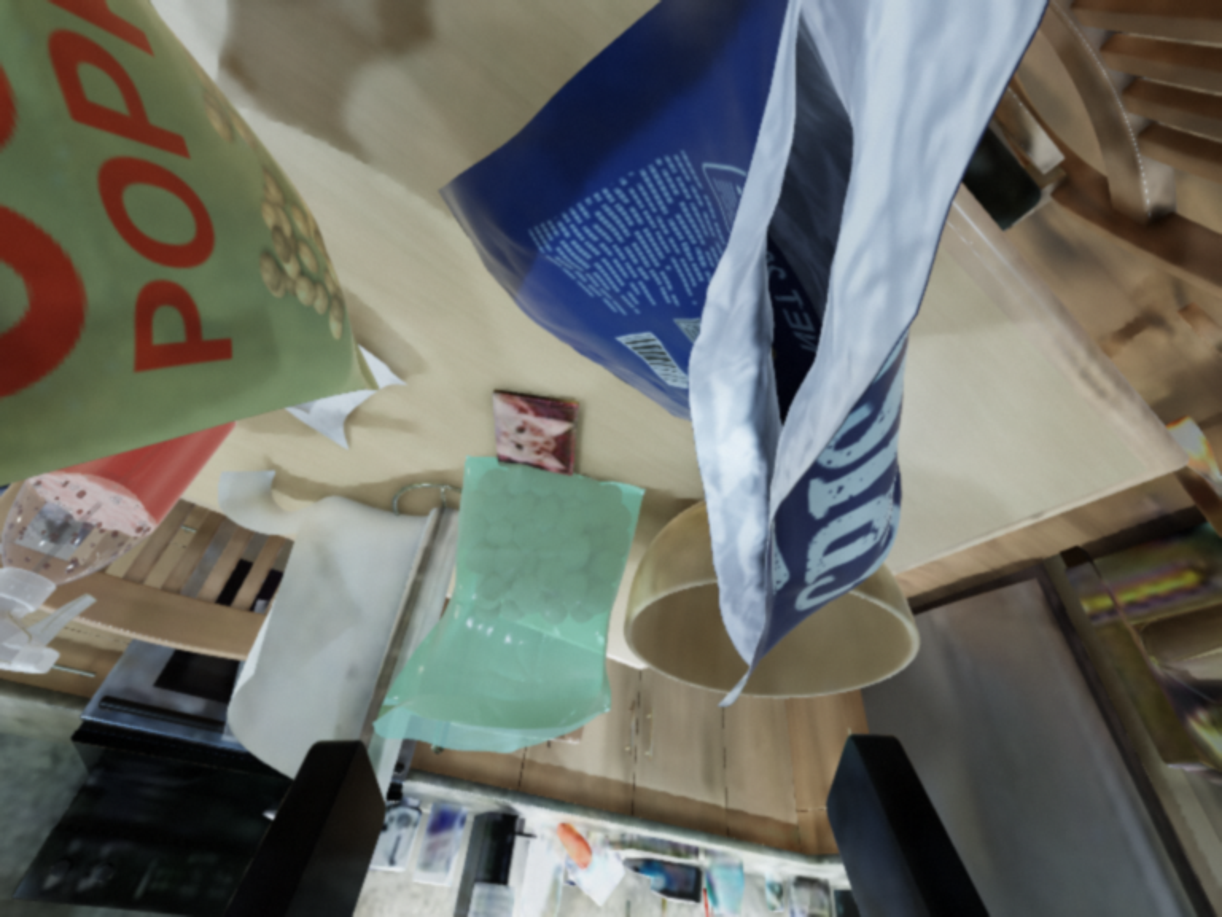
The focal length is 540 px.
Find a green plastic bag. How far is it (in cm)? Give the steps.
Location: (513, 559)
Edge pixels: (484, 751), (540, 469)
Apparent size = sqrt((540 - 484)^2 + (751 - 469)^2) = 288 px
Real size: about 25.0 cm
Distance from the camera = focal length * real size / apparent size = 540 * 25.0 / 288 = 46.9 cm
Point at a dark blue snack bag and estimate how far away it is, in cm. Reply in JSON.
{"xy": [813, 167], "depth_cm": 16.6}
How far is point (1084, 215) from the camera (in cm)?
57.0
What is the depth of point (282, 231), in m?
0.184
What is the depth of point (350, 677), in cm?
48.8
